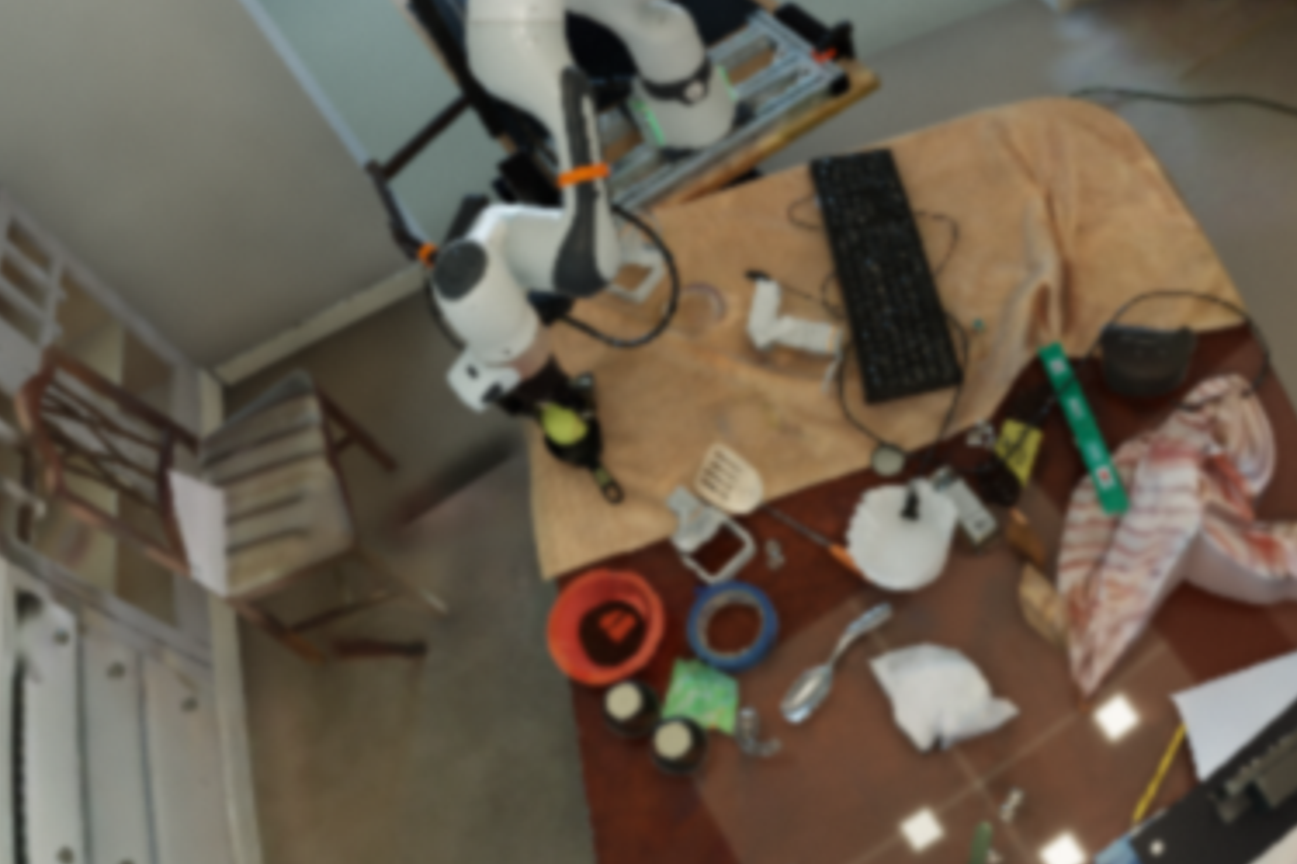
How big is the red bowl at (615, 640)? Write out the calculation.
Actual size ~ 14.4 cm
Opposite edges: (605, 569), (605, 682)
Apparent size = 682 - 569 = 113 px
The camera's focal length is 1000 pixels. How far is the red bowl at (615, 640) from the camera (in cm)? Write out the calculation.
Depth = focal length * actual size / apparent size = 1000 * 14.4 / 113 = 127.4 cm
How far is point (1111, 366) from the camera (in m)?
1.147
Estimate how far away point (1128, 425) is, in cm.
114.6
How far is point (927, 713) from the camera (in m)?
1.054
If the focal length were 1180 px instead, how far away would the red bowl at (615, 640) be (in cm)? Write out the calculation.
Depth = focal length * actual size / apparent size = 1180 * 14.4 / 113 = 150.4 cm
